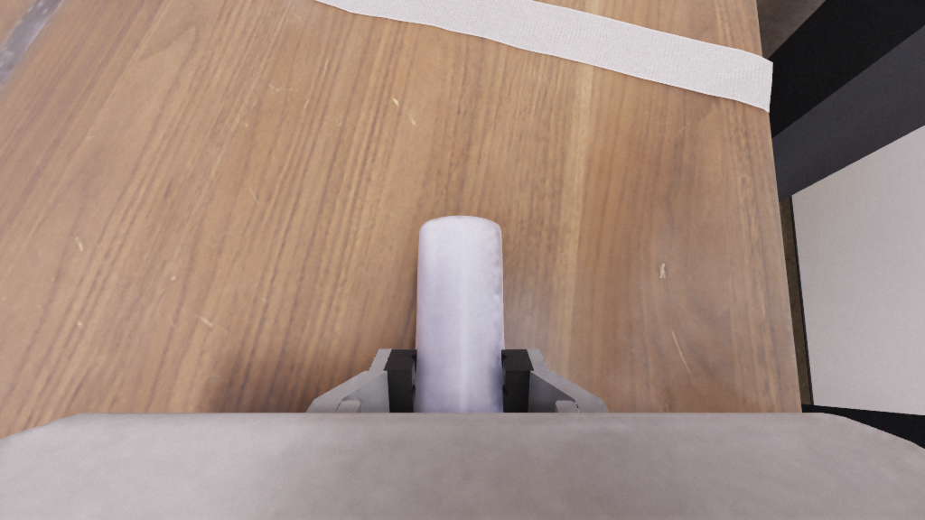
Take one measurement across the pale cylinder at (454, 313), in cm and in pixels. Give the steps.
True size ≈ 3.3 cm
Edge pixels: (416, 313), (503, 315)
Size in the image = √((503 - 416)² + (315 - 313)²) = 87 px
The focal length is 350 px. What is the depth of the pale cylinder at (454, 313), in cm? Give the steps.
Distance = focal length × true size / size in the image = 350 × 3.3 / 87 = 13.3 cm
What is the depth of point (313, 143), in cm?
20.0
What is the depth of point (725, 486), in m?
0.063
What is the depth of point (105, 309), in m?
0.169
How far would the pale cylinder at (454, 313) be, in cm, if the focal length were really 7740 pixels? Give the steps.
Distance = focal length × true size / size in the image = 7740 × 3.3 / 87 = 293.6 cm
